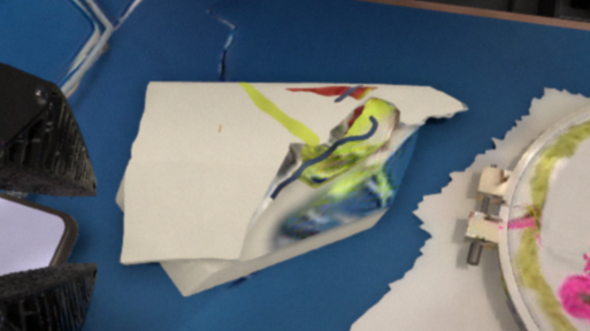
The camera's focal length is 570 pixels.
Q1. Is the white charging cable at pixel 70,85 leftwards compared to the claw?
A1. Yep.

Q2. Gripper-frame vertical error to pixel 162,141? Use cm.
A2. Move 4.2 cm up.

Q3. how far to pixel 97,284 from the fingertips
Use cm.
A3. It's 8.9 cm.

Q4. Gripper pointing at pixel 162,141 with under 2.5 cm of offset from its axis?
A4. Nope.

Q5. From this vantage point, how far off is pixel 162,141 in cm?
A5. 28.5 cm, roughly.

